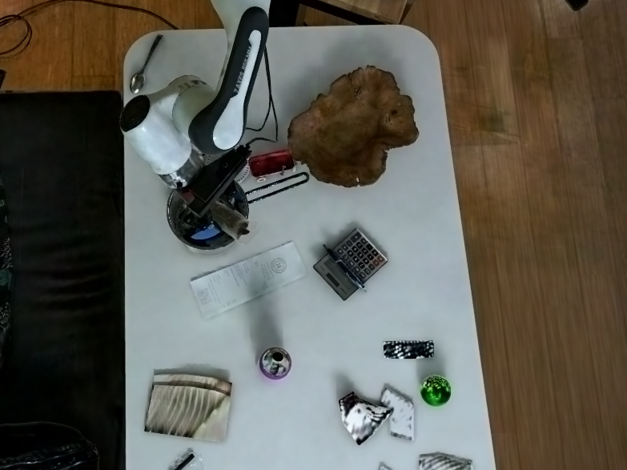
Is the striped beige folded sheet at 203,396's width under 0.3 metres?
Answer:
yes
